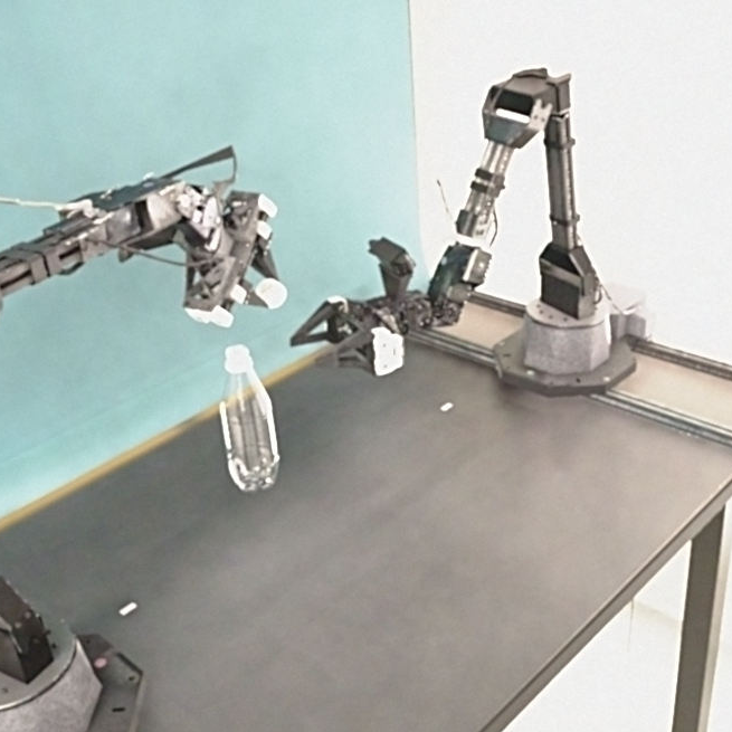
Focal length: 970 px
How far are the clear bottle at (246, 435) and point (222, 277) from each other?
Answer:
It's about 27.5cm.
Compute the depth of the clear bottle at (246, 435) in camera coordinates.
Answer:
Somewhere near 124.7cm.
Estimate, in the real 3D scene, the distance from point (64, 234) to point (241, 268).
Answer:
roughly 23.4cm
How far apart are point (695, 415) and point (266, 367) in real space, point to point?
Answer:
Straight line: 66.8cm.
